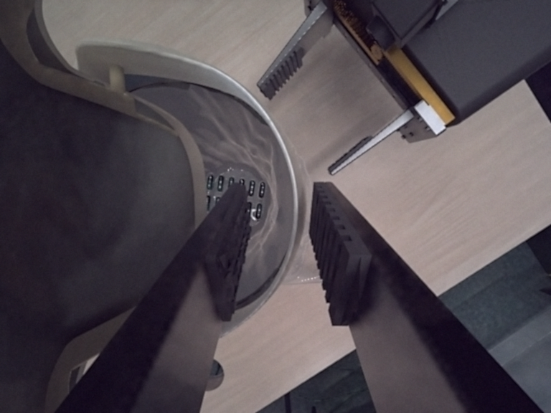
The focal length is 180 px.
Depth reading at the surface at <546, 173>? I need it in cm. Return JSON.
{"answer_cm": 22.4}
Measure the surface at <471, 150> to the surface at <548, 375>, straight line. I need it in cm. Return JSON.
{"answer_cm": 128.0}
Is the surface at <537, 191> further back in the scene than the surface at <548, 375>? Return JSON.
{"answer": false}
